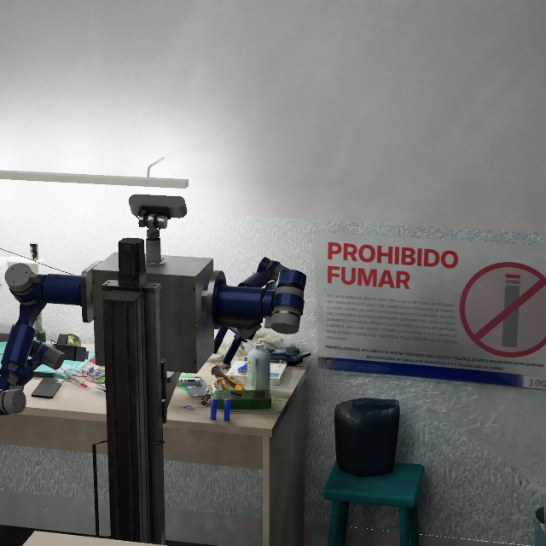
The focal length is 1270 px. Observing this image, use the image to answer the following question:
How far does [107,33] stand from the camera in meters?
4.080

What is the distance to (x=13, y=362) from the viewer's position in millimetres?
3398

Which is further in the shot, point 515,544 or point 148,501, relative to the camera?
point 515,544

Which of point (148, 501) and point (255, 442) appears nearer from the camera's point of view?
point (148, 501)

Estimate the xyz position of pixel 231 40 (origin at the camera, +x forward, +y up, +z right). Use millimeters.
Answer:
(3997, 732, -130)

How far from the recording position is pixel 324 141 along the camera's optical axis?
158.31 inches

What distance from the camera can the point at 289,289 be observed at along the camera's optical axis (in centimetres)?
327.8

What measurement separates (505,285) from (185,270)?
1210 millimetres

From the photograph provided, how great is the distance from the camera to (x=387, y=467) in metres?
4.130

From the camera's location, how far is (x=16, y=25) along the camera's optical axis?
4138mm

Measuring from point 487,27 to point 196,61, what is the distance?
0.918 meters

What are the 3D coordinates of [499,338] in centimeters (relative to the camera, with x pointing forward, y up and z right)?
(407.1, -20.9, 72.6)

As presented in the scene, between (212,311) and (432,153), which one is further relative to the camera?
(432,153)

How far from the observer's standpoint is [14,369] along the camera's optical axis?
3378 mm

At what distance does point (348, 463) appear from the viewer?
4.125m

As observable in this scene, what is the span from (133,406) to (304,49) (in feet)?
4.512

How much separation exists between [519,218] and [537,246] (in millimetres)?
107
